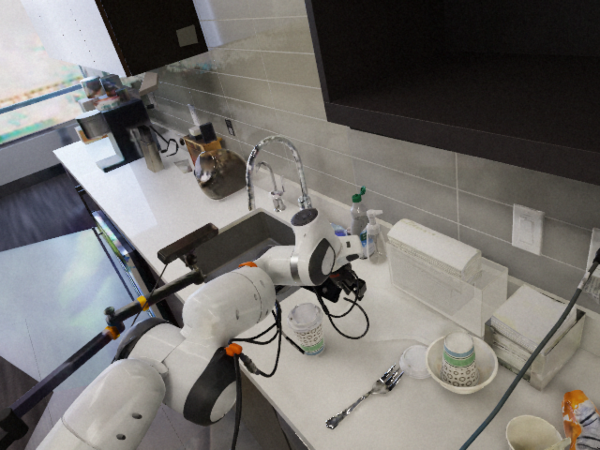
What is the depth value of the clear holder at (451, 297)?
42.5 inches
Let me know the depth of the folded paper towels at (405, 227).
45.9 inches
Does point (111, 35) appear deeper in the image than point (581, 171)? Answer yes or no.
yes
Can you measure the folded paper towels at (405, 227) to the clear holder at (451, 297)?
8.6 inches
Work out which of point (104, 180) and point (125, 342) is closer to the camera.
point (125, 342)
